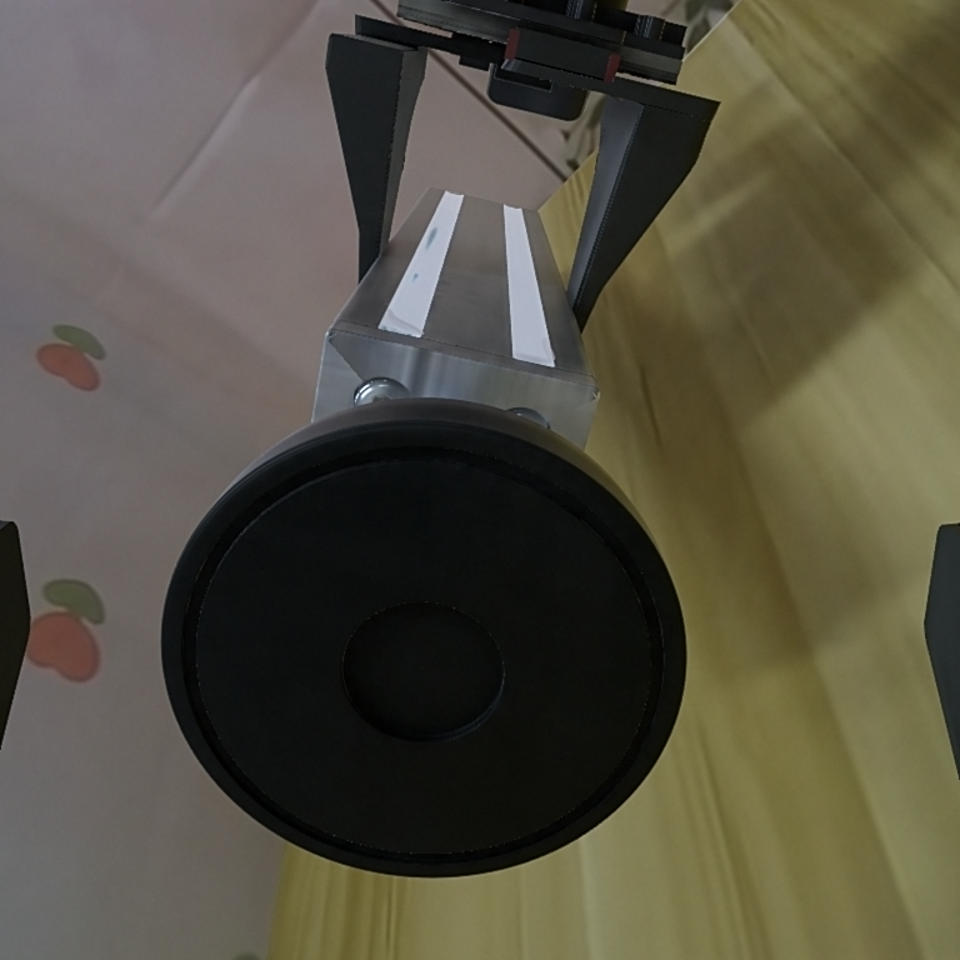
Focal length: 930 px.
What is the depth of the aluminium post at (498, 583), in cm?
10.1
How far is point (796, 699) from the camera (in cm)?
24.7
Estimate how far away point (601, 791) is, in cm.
10.9
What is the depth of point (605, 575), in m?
0.098
